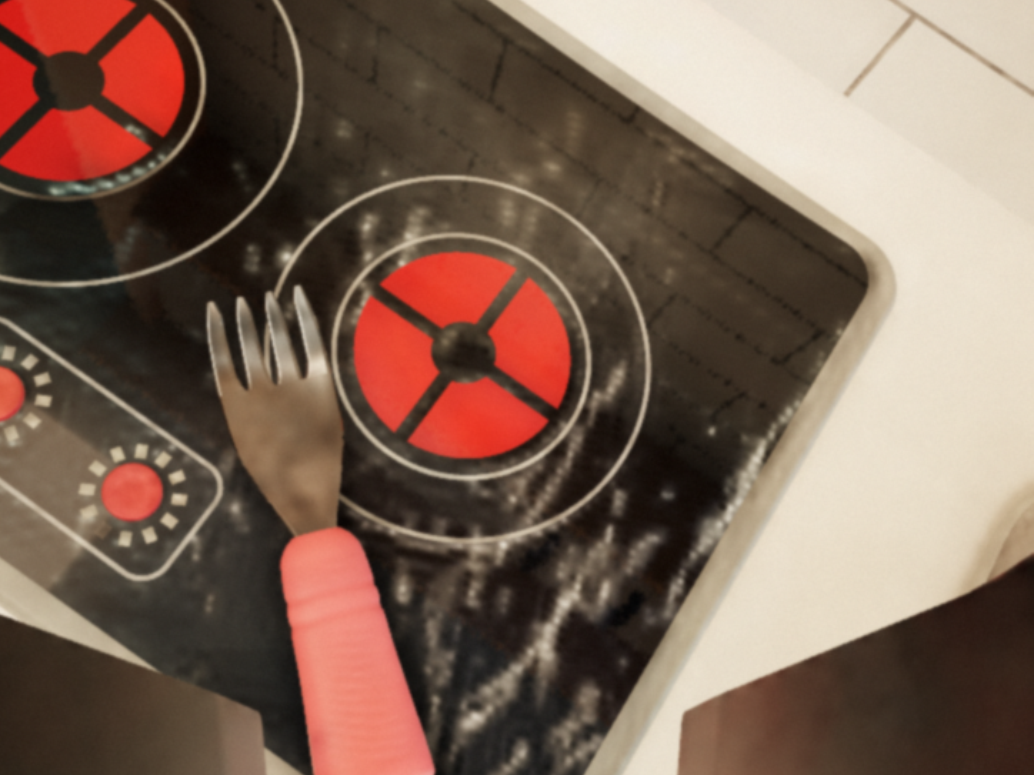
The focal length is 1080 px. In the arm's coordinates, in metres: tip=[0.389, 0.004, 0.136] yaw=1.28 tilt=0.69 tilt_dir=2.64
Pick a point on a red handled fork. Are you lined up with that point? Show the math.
Red handled fork: at (376, 774)
Where the gripper would land if lowered straight down: (386, 747)
Error right in the picture ≈ -0.003 m
Error up in the picture ≈ -0.005 m
Picture right, in the arm's axes = (cos(yaw), sin(yaw)) = (cos(1.28), sin(1.28)) = (0.287, 0.958)
Picture up, in the arm's axes = (-sin(yaw), cos(yaw)) = (-0.958, 0.287)
Move = error right × picture right + error up × picture up = -0.003 × (0.287, 0.958) + (-0.005) × (-0.958, 0.287) = (0.004, -0.004) m
New position = tip + move = (0.389, 0.004) + (0.004, -0.004) = (0.393, 0.000) m
Distance to move = √(0.004² + (-0.004)²) = 0.006 m
Lined up (within 0.02 m)? 0.006 < 0.02, so yes
